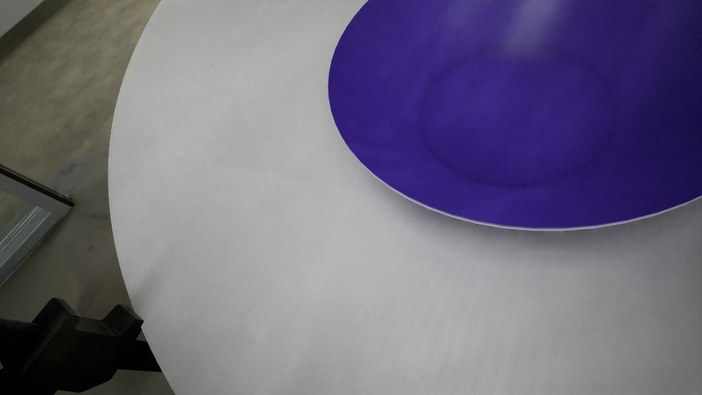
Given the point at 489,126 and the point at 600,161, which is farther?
the point at 489,126

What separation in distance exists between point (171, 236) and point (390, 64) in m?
0.191

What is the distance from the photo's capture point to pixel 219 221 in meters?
0.239

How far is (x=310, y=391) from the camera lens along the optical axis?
6.76 inches

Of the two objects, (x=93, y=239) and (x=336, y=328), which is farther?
(x=93, y=239)

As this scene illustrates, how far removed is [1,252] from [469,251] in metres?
1.854

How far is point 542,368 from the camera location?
0.493ft

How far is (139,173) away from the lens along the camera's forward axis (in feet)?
0.939

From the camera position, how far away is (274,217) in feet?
0.747

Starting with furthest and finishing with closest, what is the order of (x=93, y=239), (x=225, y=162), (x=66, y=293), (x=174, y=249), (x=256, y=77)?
(x=93, y=239) > (x=66, y=293) > (x=256, y=77) > (x=225, y=162) > (x=174, y=249)

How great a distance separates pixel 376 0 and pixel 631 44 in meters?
0.148

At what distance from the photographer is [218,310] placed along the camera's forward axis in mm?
207

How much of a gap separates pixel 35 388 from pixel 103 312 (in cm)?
120.1

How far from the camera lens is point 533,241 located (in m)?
0.176

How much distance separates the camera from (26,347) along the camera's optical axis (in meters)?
0.174

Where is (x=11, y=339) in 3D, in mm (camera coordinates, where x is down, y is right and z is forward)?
(68, -163, 167)

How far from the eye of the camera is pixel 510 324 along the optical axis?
16.2 centimetres

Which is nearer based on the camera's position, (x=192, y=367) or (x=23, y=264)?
(x=192, y=367)

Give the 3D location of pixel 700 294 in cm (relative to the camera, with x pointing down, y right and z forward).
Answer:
(4.1, 14.8, 14.7)

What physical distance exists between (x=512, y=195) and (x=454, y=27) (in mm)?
132

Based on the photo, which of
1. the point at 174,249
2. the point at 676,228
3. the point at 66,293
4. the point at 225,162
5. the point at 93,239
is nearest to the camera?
the point at 676,228

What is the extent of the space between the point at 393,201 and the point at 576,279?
9.8 centimetres

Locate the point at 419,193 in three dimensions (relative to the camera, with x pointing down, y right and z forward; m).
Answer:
(-0.002, 0.030, 0.155)
